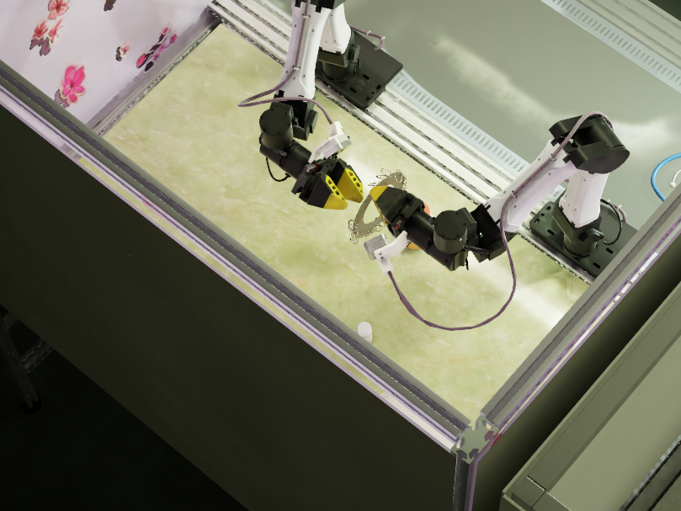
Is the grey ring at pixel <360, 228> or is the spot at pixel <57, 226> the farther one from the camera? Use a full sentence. Comparing the grey ring at pixel <360, 228> with the spot at pixel <57, 226>, the object at greater depth is the grey ring at pixel <360, 228>.
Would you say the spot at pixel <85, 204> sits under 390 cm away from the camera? yes
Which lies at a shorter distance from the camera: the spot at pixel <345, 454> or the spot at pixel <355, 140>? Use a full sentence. Of the spot at pixel <345, 454> and the spot at pixel <355, 140>, the one in front from the camera's view is the spot at pixel <345, 454>.
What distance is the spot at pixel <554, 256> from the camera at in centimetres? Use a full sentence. In camera coordinates, the spot at pixel <554, 256> has a depth of 344 cm.
